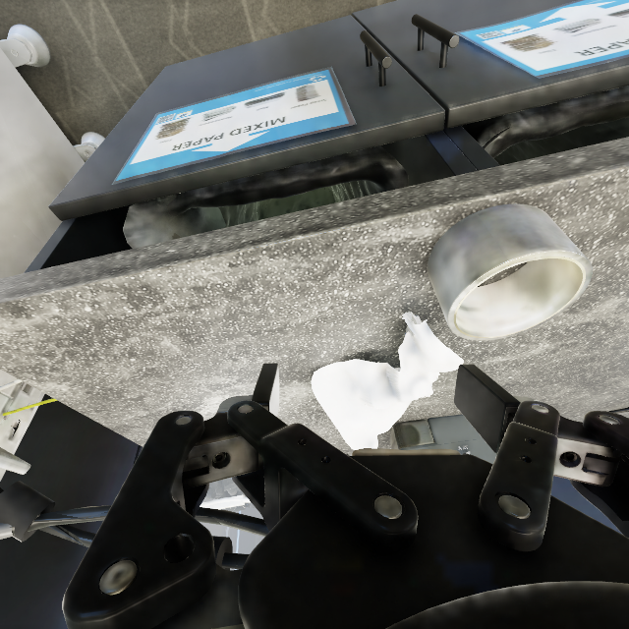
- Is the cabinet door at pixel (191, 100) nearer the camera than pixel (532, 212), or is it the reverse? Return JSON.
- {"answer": "pixel (532, 212)"}
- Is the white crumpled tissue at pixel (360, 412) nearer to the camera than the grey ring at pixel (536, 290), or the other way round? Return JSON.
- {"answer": "grey ring"}
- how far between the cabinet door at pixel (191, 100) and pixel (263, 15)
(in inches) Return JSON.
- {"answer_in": 16.8}
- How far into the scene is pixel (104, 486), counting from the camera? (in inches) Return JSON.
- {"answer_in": 31.3}
